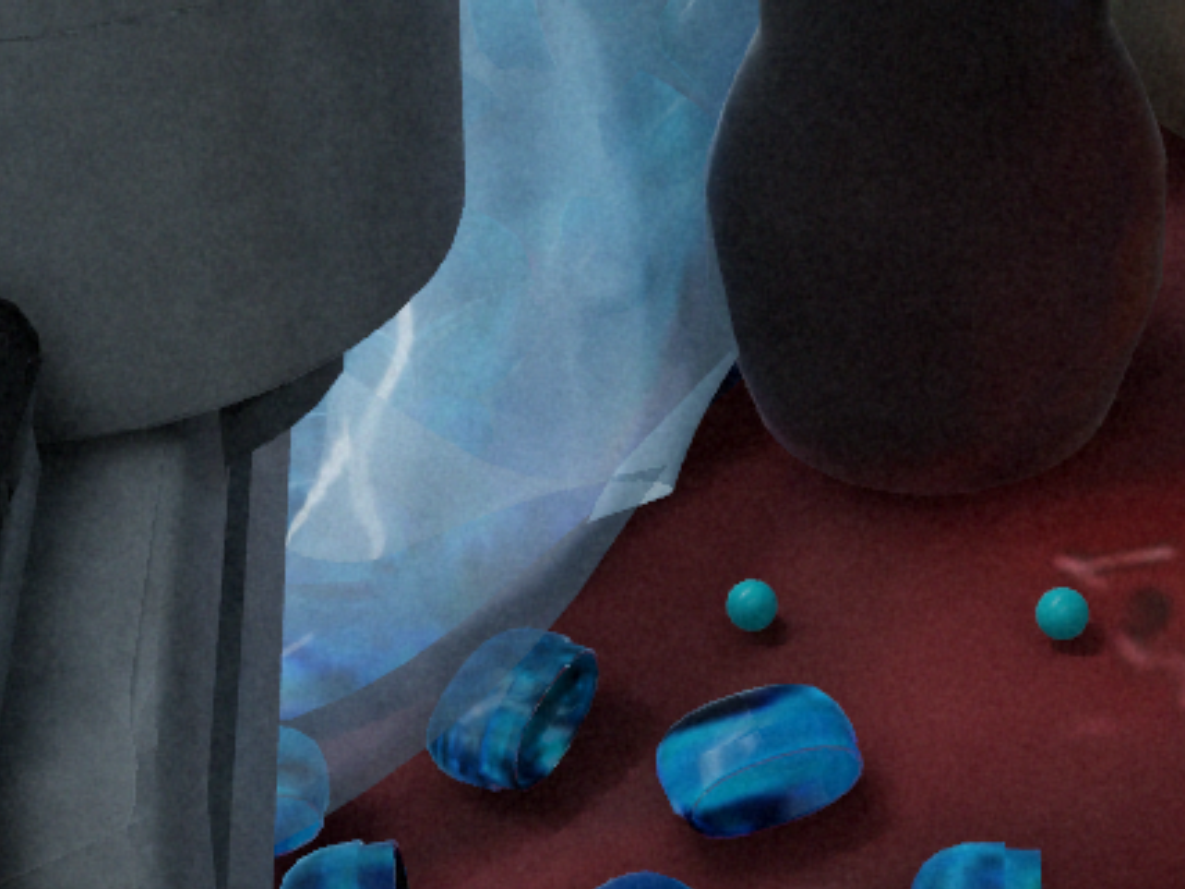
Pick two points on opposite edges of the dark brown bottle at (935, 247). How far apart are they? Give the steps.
Actual span ≈ 9.1 cm
Opposite edges: (715, 247), (1164, 247)
Span in pixels = 1164 − 715 = 449 px
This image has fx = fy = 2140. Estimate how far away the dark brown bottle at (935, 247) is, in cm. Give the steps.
Depth = focal length × actual span ÷ span in pixels = 2140 × 9.1 ÷ 449 = 43.4 cm
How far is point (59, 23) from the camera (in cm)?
16.9
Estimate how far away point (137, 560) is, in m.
0.18
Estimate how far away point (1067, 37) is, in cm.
39.8
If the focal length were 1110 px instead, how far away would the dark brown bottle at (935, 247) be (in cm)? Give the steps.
Depth = focal length × actual span ÷ span in pixels = 1110 × 9.1 ÷ 449 = 22.5 cm
